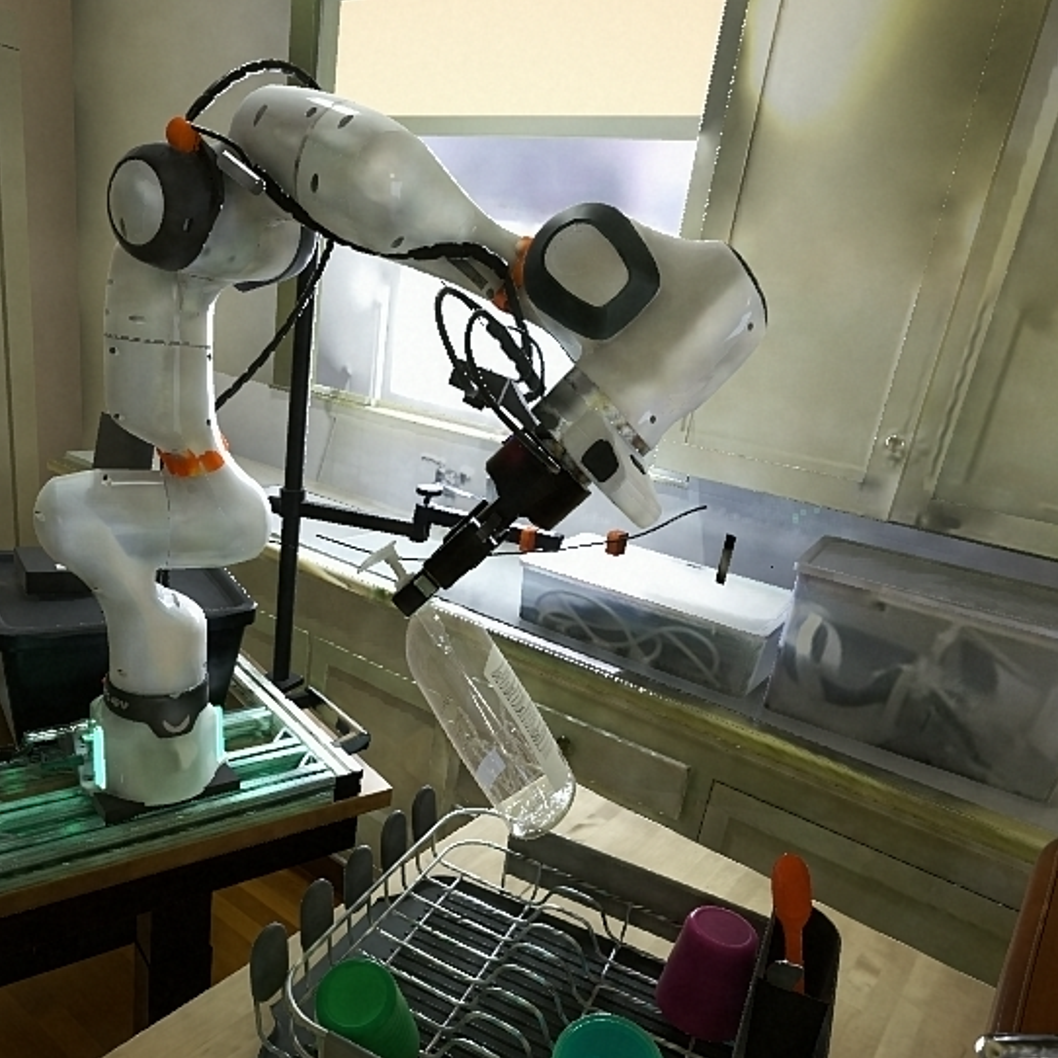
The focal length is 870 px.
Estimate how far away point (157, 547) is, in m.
0.94
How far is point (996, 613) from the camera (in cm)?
124.1
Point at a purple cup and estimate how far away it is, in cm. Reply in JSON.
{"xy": [693, 978], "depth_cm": 69.9}
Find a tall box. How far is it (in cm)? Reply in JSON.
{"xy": [932, 676], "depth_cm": 131.5}
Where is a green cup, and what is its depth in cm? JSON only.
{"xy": [350, 996], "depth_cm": 59.7}
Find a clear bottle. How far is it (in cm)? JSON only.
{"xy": [531, 789], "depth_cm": 70.1}
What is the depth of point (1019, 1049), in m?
0.51
